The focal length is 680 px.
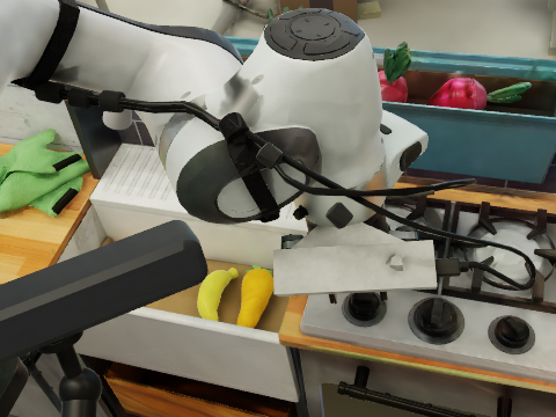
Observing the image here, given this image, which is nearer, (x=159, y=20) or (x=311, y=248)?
(x=311, y=248)

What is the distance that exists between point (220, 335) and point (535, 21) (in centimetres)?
168.5

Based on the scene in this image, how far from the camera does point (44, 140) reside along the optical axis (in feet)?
3.26

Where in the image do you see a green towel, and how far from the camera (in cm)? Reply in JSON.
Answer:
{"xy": [46, 187], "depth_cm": 96.4}

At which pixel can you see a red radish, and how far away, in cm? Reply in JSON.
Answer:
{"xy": [470, 99], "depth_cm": 78.8}

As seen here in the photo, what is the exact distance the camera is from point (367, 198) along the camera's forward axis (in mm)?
570

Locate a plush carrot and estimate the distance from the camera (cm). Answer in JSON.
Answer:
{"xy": [255, 282], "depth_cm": 90.4}

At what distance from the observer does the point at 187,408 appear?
1039 mm

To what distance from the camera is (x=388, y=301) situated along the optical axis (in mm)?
782

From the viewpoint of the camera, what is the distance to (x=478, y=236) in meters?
0.83

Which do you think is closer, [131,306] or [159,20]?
[131,306]

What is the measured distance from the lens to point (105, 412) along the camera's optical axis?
1.14 metres

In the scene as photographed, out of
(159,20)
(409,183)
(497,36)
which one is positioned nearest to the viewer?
(409,183)

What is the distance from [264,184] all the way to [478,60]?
0.44m

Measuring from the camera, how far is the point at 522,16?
2.11 meters

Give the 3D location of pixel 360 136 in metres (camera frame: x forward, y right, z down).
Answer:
(0.516, 0.062, -0.054)

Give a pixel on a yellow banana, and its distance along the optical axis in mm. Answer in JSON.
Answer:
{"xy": [204, 305], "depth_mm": 891}

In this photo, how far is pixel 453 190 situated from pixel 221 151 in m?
0.51

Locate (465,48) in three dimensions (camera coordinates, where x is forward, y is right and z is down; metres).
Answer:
(2.036, 0.553, -0.475)

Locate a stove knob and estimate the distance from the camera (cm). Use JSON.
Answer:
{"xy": [367, 305], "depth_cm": 76.6}

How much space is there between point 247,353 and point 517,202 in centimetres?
39.2

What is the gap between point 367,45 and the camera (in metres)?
0.49
